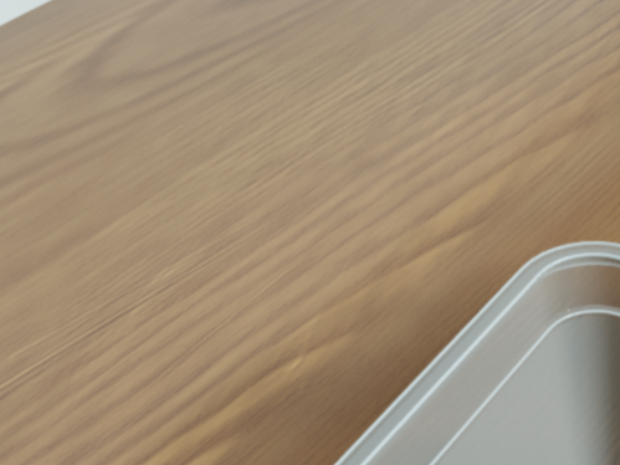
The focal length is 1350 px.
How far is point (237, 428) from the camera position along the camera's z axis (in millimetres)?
480

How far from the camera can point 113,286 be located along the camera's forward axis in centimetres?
56.3

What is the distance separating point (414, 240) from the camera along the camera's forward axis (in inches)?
21.84

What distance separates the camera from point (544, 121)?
2.023 ft

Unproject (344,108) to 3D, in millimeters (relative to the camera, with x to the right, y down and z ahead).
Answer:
(17, -60, 655)

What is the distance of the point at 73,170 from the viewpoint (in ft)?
2.12

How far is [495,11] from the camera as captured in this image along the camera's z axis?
719 millimetres

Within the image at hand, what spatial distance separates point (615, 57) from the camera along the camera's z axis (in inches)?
25.84

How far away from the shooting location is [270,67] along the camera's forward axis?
70.3 cm

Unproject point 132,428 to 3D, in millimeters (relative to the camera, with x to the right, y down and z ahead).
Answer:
(-61, 68, 489)

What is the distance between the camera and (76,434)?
49.2 centimetres
